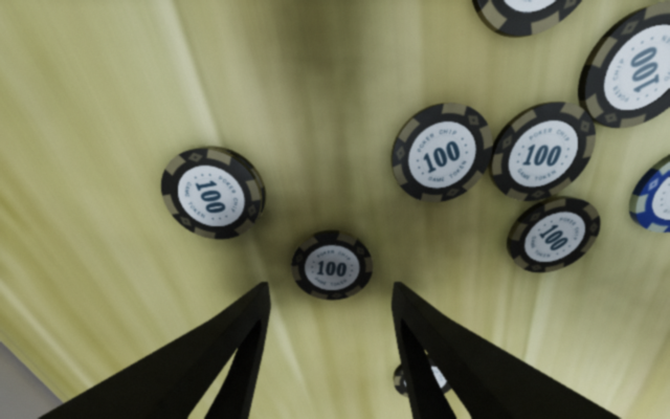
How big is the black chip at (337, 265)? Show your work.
Actual size ≈ 4.0 cm
Edges: (291, 265), (372, 265)
Size in the image = 372 - 291 = 81 px
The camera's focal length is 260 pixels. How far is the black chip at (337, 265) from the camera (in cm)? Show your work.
Depth = focal length * actual size / size in the image = 260 * 4.0 / 81 = 12.8 cm
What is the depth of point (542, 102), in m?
0.099
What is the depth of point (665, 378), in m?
0.170
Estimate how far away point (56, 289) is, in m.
0.134
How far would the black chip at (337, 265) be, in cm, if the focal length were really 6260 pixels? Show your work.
Depth = focal length * actual size / size in the image = 6260 * 4.0 / 81 = 309.1 cm
